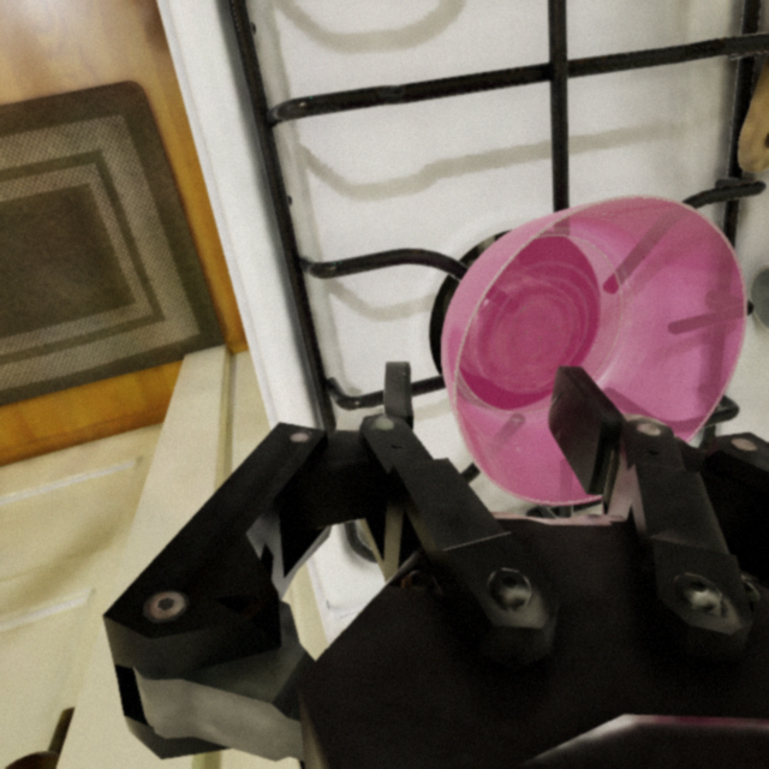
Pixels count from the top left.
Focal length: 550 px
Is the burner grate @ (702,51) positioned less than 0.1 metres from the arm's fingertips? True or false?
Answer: False
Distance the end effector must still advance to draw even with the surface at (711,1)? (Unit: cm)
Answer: 15.0 centimetres
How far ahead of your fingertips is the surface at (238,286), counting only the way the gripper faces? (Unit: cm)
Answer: 10.4 centimetres
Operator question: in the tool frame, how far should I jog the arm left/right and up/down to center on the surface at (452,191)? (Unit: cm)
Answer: 0.5 centimetres right, 4.7 centimetres up
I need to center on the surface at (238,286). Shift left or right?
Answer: Left
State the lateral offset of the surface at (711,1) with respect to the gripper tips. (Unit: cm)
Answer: 12.4 centimetres right
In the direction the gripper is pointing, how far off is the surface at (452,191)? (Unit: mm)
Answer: 125 millimetres
